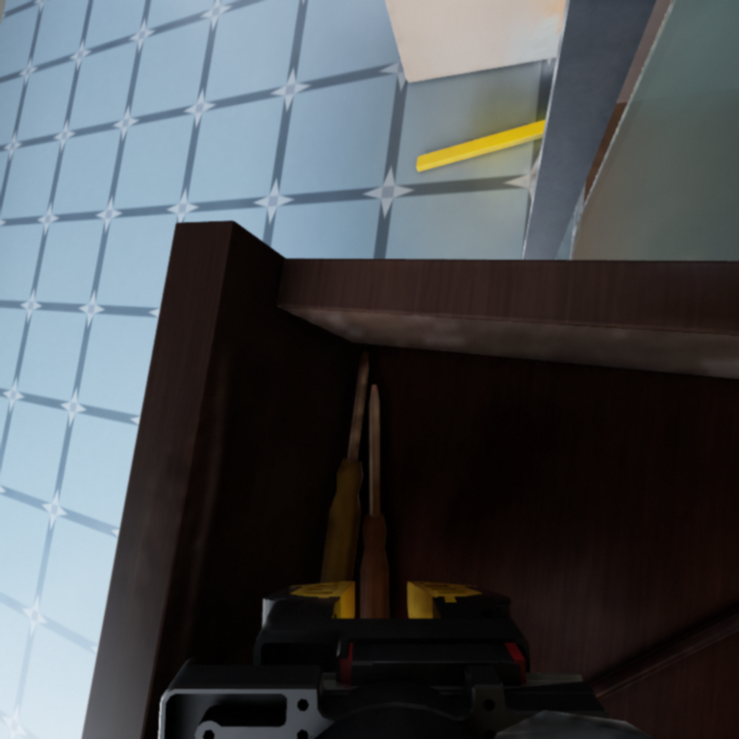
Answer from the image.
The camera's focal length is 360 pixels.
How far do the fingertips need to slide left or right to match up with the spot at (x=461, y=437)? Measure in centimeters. 4.4 centimeters to the right
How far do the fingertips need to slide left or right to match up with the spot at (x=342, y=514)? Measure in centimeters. 2.0 centimeters to the left
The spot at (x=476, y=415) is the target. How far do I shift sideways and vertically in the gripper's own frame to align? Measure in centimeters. 5.2 centimeters to the right and 8.7 centimeters up
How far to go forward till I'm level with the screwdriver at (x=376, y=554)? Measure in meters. 0.014 meters
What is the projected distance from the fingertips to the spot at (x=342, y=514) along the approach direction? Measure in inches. 0.6 inches
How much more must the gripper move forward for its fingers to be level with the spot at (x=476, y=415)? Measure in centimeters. 1.0 centimeters
